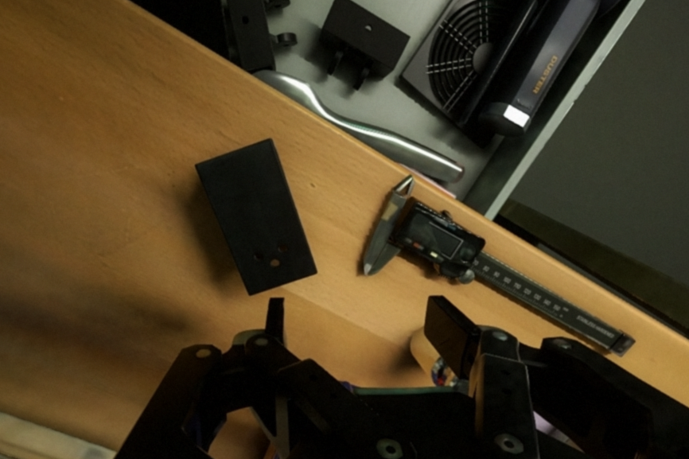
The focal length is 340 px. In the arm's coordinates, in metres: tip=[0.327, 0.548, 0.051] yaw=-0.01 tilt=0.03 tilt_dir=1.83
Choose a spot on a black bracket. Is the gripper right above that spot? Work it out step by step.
Black bracket: pixel (348, 20)
Spot straight below the gripper: (331, 260)
Gap right in the image ~ 0.023 m
Gap up in the image ~ 0.191 m
Image right, in the arm's axes = (cos(yaw), sin(yaw)) = (cos(-0.01), sin(-0.01)) = (1.000, -0.010)
Image up, in the arm's axes = (-sin(yaw), cos(yaw)) = (0.010, 1.000)
Move = gap right * image right + gap up * image up = 0.023 * (1.000, -0.010) + 0.191 * (0.010, 1.000) = (0.025, 0.191) m
Goal = tip + move = (0.327, 0.548) + (0.025, 0.191) = (0.352, 0.739) m
Length of the move = sqrt(0.025**2 + 0.191**2) = 0.193 m
Lined up (within 0.02 m)? 0.193 >= 0.02, so no
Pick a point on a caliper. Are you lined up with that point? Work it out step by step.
Caliper: pixel (441, 235)
Spot straight below the gripper: (331, 260)
Gap right in the image ~ 0.073 m
Gap up in the image ~ 0.022 m
Image right, in the arm's axes = (cos(yaw), sin(yaw)) = (cos(-0.01), sin(-0.01)) = (1.000, -0.010)
Image up, in the arm's axes = (-sin(yaw), cos(yaw)) = (0.010, 1.000)
Move = gap right * image right + gap up * image up = 0.073 * (1.000, -0.010) + 0.022 * (0.010, 1.000) = (0.073, 0.021) m
Goal = tip + move = (0.327, 0.548) + (0.073, 0.021) = (0.400, 0.569) m
Length of the move = sqrt(0.073**2 + 0.021**2) = 0.076 m
Lined up (within 0.02 m)? 0.076 >= 0.02, so no
